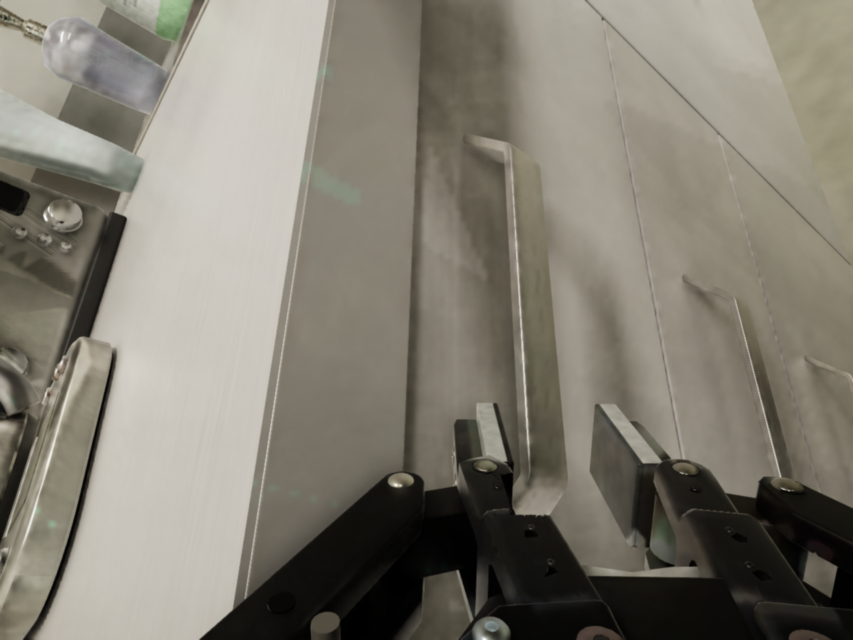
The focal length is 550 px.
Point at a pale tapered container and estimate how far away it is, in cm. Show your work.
Position in the image: (122, 171)
Edge pixels: (51, 171), (73, 126)
Size in pixels = √((73 - 51)² + (171 - 126)²) = 50 px
Actual size ≈ 5.1 cm
Distance from the camera = focal length × actual size / size in pixels = 550 × 5.1 / 50 = 56.1 cm
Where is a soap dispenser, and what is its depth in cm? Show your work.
Position in the image: (123, 68)
Edge pixels: (66, 81), (91, 23)
Size in pixels = √((91 - 66)² + (81 - 23)²) = 63 px
Actual size ≈ 7.5 cm
Distance from the camera = focal length × actual size / size in pixels = 550 × 7.5 / 63 = 65.5 cm
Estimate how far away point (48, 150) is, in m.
0.542
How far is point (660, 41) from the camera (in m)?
0.514
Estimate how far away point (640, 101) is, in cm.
42.3
